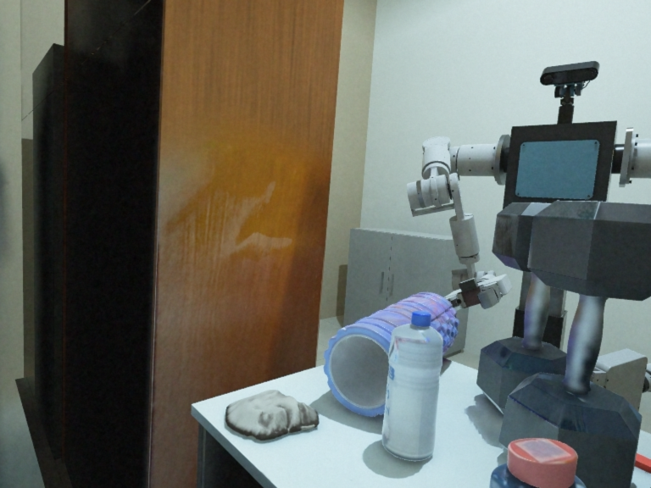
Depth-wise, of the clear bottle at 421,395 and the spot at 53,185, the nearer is the clear bottle at 421,395.
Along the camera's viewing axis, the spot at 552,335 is 50.2 inches out.
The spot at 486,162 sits 54.7 inches from the camera.
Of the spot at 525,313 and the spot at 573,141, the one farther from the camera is the spot at 573,141.
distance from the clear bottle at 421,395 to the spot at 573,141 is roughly 42.5 inches
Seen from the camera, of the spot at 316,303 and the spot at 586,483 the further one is the spot at 316,303.
